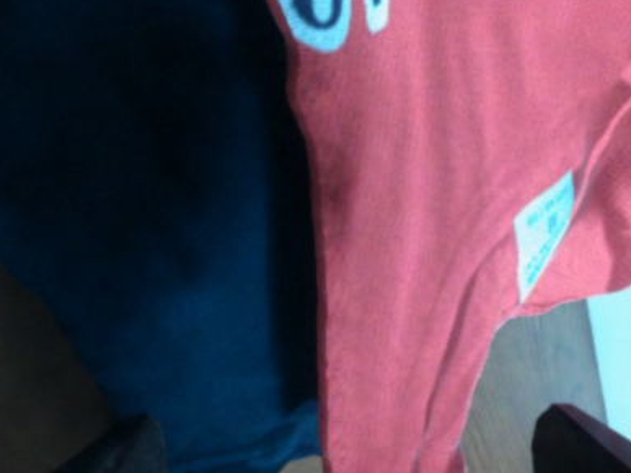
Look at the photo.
Of the point at (x=119, y=35) and the point at (x=126, y=358), the lower depth value goes to the point at (x=119, y=35).
The red shirt at (x=514, y=10) sits 17.7 cm from the camera.
The point at (x=273, y=371) lies at roughly 19.4 cm from the camera.
Weighing the point at (x=61, y=147) against the point at (x=540, y=137) for camera distance, the nearer is the point at (x=61, y=147).
distance from the point at (x=263, y=190) to the red shirt at (x=514, y=10) is roughly 9.3 cm
The distance between the lens and the point at (x=263, y=190) is 17.6 cm.
